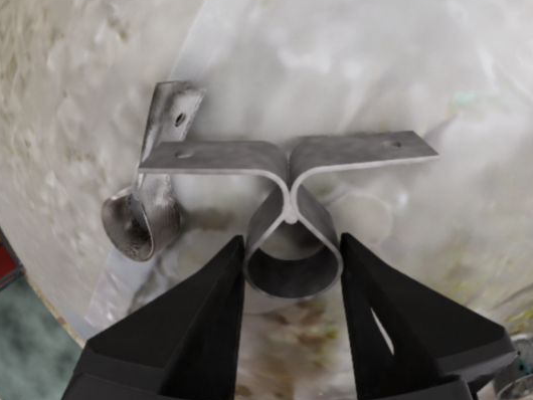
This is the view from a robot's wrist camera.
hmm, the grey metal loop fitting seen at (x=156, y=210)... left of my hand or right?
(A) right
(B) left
(B)
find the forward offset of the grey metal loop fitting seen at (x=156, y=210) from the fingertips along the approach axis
1.8 cm
